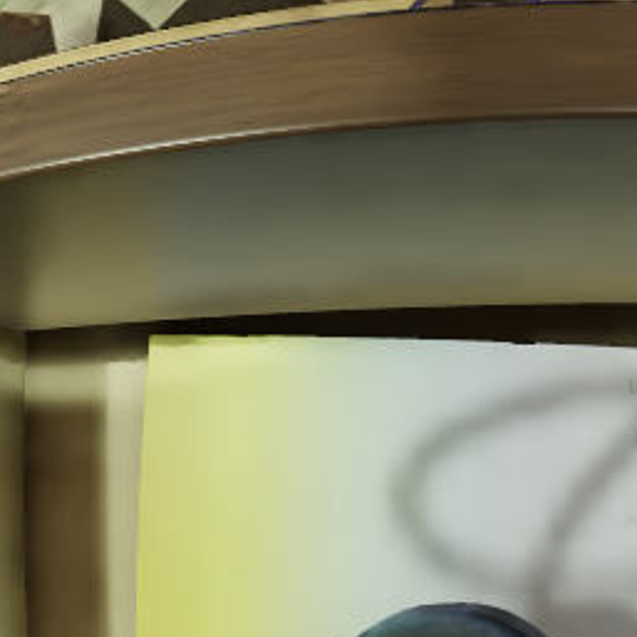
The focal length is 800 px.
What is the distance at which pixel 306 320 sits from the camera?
0.207 metres

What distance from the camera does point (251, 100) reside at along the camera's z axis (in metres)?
0.099

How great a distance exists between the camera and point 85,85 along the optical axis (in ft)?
0.352

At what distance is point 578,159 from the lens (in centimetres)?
10.0

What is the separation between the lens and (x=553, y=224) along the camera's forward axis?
128mm

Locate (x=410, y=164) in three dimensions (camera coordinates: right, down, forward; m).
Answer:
(0.012, -0.021, 0.106)

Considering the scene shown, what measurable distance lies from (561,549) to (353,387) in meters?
0.061

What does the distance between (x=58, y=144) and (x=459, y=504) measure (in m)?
0.116

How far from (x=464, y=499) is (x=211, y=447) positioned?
2.48 inches

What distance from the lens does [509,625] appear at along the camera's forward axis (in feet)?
0.370

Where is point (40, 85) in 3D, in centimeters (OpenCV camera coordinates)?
(-4.1, -3.5, 11.0)

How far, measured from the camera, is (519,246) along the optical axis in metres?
0.142

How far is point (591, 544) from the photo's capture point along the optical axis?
0.536ft

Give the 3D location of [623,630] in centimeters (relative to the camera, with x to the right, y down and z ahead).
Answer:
(6.7, 6.8, 15.8)

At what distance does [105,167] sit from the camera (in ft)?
0.349
